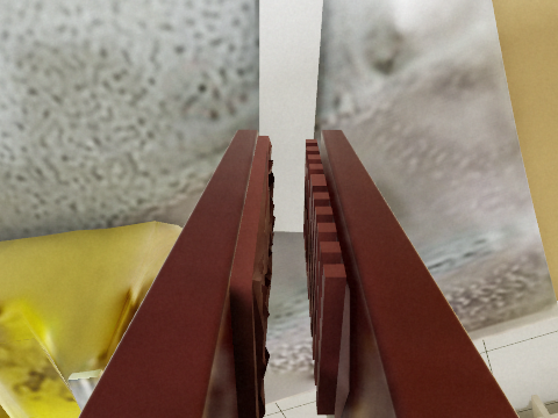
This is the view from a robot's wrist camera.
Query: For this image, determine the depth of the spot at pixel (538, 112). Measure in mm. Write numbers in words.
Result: One hundred twenty millimetres
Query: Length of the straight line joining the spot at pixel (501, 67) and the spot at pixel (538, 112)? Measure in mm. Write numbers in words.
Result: Twenty millimetres
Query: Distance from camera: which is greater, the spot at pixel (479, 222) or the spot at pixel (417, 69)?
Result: The spot at pixel (479, 222)
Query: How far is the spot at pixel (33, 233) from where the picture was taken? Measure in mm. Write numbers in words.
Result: One hundred thirty-nine millimetres
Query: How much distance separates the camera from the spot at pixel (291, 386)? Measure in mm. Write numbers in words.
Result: One hundred seventy-seven millimetres
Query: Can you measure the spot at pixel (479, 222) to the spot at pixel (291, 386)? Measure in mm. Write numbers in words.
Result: One hundred five millimetres
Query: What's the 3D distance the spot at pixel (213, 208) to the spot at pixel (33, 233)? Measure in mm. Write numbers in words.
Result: One hundred twenty millimetres
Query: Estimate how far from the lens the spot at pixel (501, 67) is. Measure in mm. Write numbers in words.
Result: One hundred thirteen millimetres
